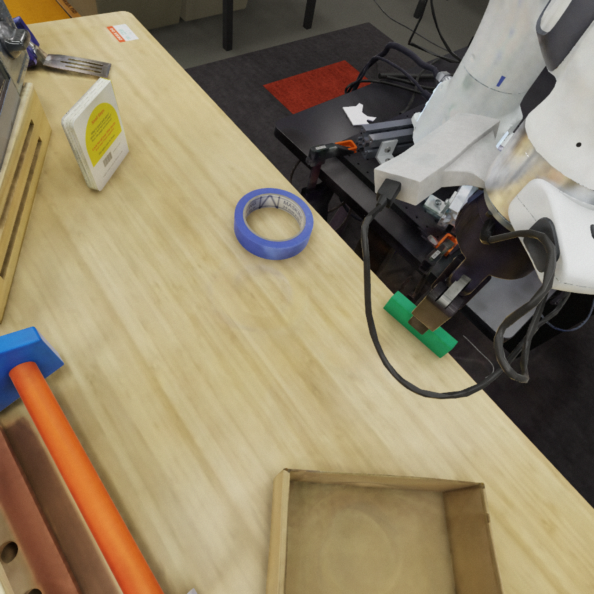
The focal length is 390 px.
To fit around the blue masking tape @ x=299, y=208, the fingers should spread ten centimetres.
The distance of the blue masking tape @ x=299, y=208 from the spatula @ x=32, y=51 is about forty-eight centimetres.
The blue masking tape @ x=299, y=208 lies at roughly fifty-two centimetres from the camera.
